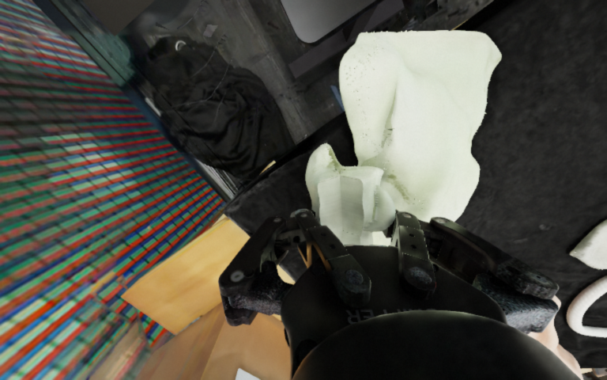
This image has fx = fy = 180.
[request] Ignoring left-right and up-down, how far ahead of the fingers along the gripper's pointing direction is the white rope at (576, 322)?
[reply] 3.0 cm.
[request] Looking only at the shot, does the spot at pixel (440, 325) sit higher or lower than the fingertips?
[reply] Lower.
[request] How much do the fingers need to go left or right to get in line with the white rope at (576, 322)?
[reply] 34.2 cm to the right.
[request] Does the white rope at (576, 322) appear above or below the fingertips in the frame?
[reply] Below.
